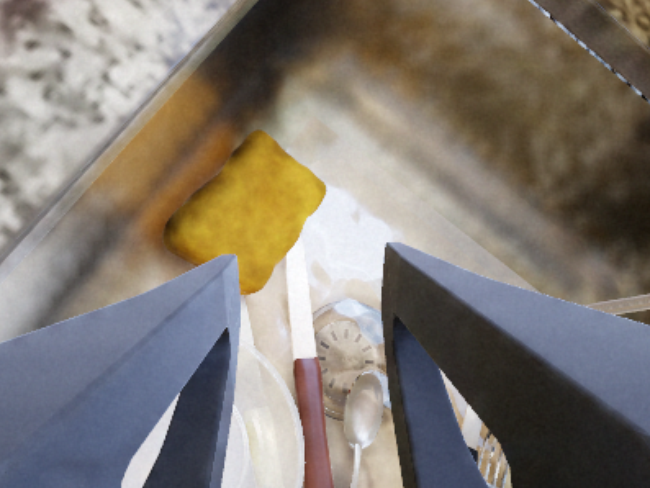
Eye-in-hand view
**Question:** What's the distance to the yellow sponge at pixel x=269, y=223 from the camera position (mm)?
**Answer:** Approximately 314 mm.

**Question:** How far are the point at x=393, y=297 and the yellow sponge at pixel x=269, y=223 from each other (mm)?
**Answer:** roughly 227 mm

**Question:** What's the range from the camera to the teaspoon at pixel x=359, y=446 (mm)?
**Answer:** Depth: 328 mm.

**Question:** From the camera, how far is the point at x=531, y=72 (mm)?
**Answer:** 326 mm or so.

